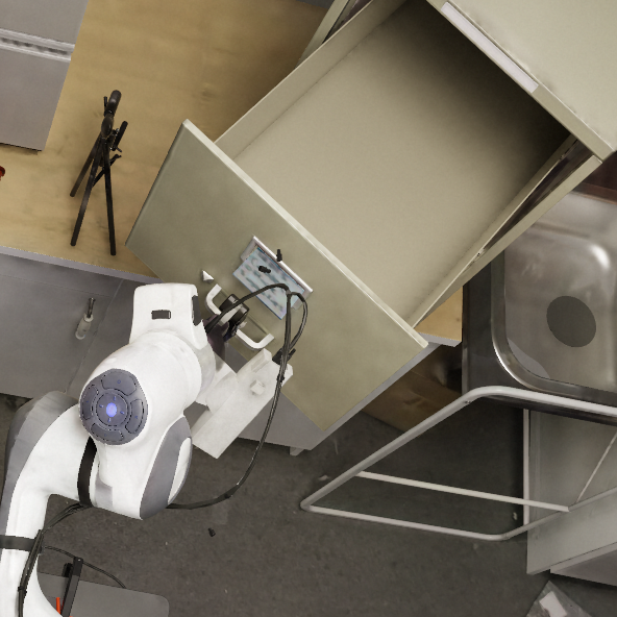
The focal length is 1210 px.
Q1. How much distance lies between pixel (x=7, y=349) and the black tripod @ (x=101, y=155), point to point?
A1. 0.68 meters.

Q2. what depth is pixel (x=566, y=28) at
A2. 1.49 meters.

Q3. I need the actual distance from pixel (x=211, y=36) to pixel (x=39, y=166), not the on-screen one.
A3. 0.44 meters.

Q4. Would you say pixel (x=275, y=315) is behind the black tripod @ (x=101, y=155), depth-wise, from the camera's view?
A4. No.

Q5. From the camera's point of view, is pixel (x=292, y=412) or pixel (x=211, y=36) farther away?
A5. Pixel (x=292, y=412).

